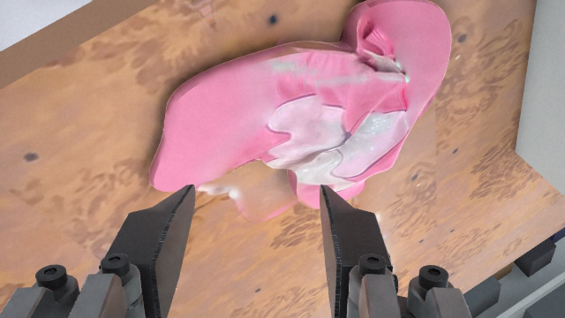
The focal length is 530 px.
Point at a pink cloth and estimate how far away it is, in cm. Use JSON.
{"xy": [292, 87], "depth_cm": 35.6}
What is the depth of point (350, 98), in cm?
37.7
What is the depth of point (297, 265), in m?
0.590
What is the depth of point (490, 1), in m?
0.435
